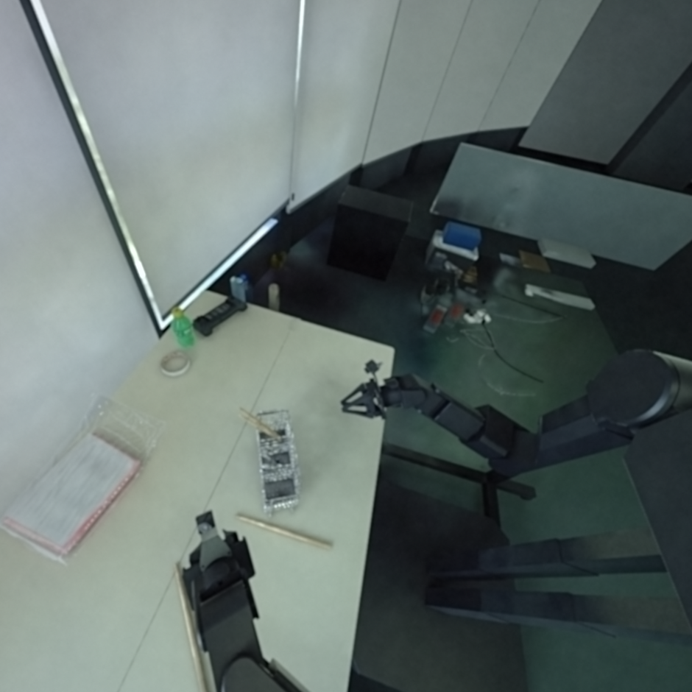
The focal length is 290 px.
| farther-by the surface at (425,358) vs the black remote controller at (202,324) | 126.2 cm |
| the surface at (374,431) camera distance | 91.3 cm |
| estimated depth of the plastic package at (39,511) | 55.1 cm |
